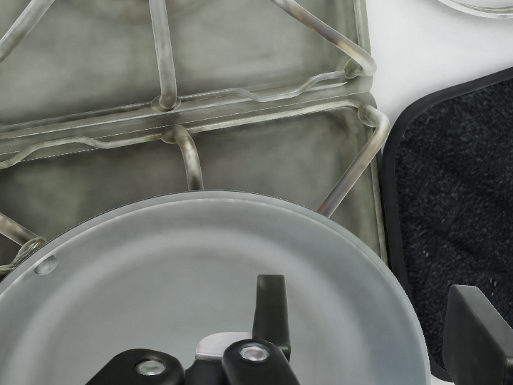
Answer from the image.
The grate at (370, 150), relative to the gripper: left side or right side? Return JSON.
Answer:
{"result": "right"}
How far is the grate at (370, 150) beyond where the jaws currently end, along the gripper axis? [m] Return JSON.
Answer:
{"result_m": 0.144}
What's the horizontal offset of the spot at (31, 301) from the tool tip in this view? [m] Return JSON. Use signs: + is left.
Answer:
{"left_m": 0.121}
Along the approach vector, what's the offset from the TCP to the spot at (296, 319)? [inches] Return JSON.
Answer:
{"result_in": 5.1}
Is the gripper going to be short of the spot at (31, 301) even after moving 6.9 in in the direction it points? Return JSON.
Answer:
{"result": false}
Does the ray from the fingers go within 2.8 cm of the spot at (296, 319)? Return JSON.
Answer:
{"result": false}
